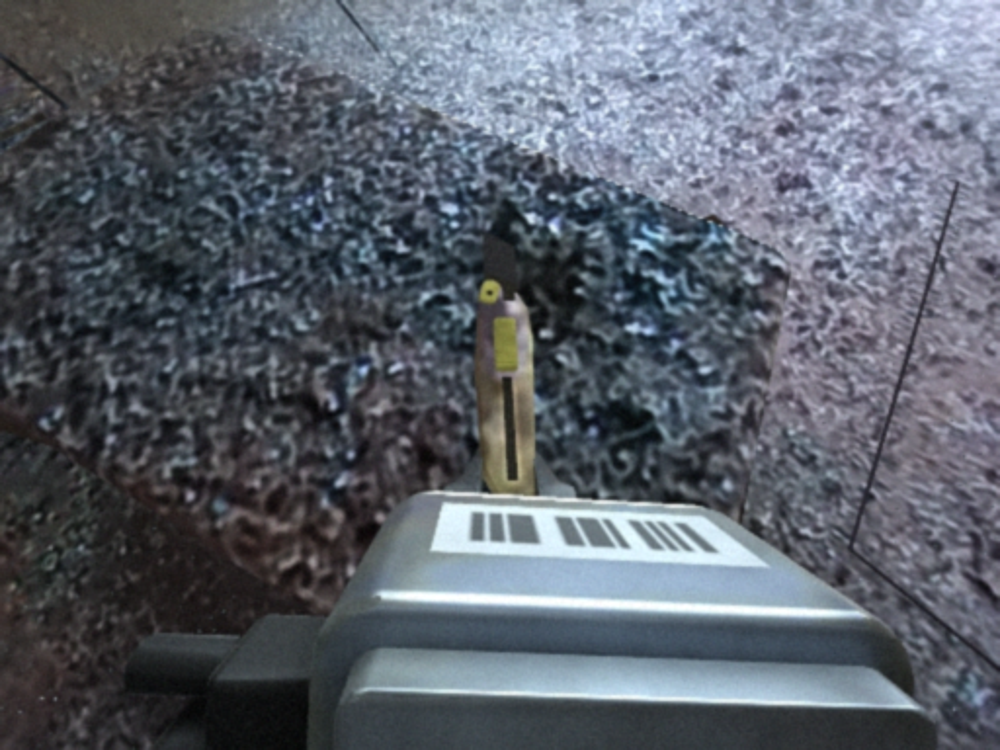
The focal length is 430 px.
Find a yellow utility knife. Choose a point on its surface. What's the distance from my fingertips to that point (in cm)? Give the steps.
Where the fingertips would meet: at (507, 455), depth ≈ 18.7 cm
Yellow utility knife: at (499, 344), depth ≈ 19.0 cm
Forward = object depth - fingertip depth = 19.0 - 18.7 = 0.3 cm
Right of the fingertips ≈ -0.4 cm
Down from the fingertips ≈ -4.8 cm
Distance = √(forward² + right² + down²) = √(0.3² + (-0.4)² + (-4.8)²) = 4.8 cm
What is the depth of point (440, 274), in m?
0.23
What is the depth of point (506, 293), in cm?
20.7
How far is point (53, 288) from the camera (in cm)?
23.1
